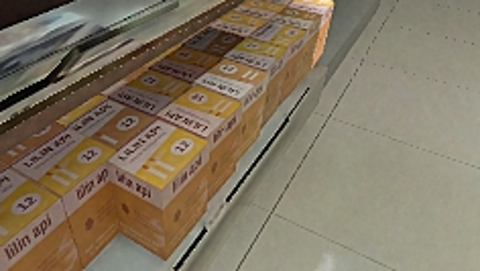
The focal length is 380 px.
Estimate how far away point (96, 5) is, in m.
0.473
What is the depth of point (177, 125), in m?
0.557
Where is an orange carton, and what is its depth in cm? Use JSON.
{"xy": [169, 206], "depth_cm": 49.2}
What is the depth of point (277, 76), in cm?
77.1
